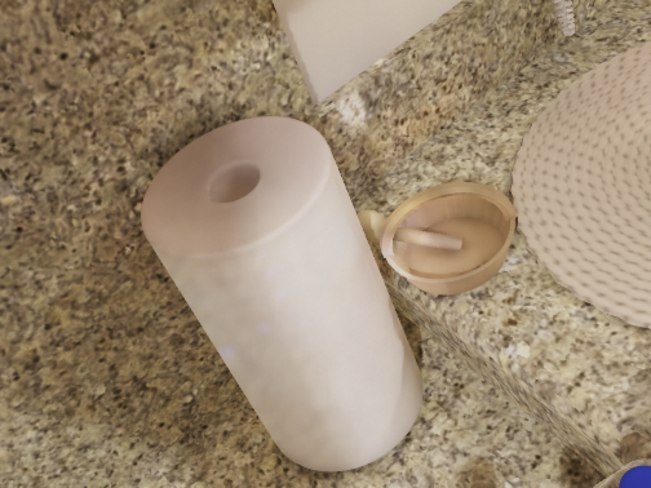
The camera is separated from the paper towel roll at (336, 323) by 0.73 m.
The distance from the camera to the small oval basket at (455, 214) is 0.85 m.
With the point at (605, 199) set to zero depth, the point at (517, 27) sits at 0.13 m.
